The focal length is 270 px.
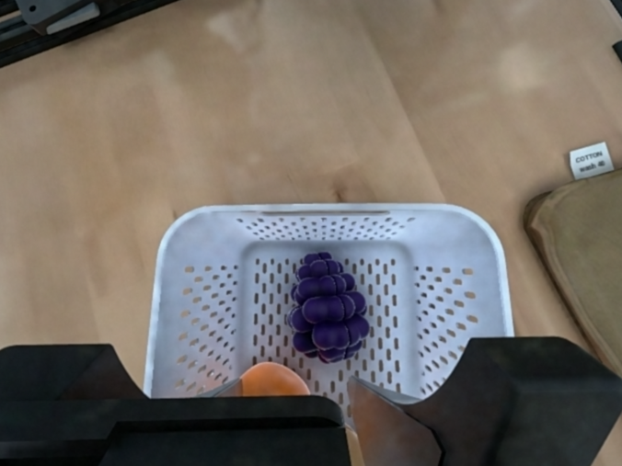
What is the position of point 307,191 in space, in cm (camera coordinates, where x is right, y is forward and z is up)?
(-0.3, 20.6, 3.3)

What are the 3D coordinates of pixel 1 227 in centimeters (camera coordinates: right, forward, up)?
(-25.7, 21.5, 0.5)

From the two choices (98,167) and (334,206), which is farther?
(98,167)

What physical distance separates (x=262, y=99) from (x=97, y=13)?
15.3 centimetres

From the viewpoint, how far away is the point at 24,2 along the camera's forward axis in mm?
201

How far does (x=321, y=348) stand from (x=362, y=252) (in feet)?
0.25

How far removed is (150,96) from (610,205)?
350 millimetres

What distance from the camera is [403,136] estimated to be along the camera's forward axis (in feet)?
0.68

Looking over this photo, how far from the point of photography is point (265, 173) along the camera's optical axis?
20.9 centimetres

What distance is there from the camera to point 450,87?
0.21 m

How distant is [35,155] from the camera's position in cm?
22.0

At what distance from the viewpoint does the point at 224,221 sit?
0.463 feet

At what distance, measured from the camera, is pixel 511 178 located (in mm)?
199

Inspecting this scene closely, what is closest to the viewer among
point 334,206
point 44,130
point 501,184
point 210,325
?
point 334,206

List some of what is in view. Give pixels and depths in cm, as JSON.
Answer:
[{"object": "white basket", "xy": [211, 235], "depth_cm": 14.8}]

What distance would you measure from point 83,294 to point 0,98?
0.651 feet

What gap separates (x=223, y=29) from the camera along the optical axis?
22.5 cm

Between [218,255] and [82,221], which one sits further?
[82,221]
